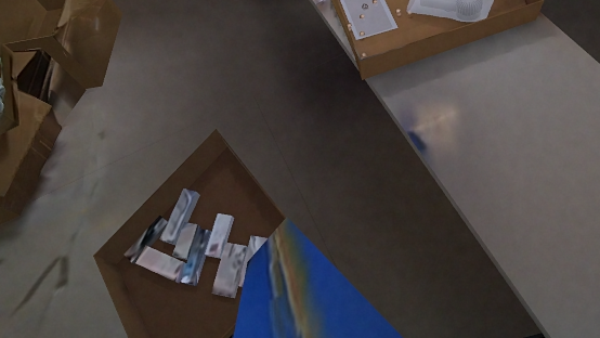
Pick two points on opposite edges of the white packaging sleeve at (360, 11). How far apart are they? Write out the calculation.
True size ~ 10.6 cm
Opposite edges: (347, 17), (385, 2)
Size in pixels = sqrt((385 - 347)**2 + (17 - 2)**2) = 41 px
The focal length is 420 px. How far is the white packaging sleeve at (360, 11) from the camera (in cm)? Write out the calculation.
Depth = focal length * true size / size in pixels = 420 * 10.6 / 41 = 108.6 cm
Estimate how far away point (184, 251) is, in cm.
123.8
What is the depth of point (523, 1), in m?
1.02
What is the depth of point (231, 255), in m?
1.22
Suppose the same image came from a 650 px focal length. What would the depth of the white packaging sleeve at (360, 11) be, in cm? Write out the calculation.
Depth = focal length * true size / size in pixels = 650 * 10.6 / 41 = 168.0 cm
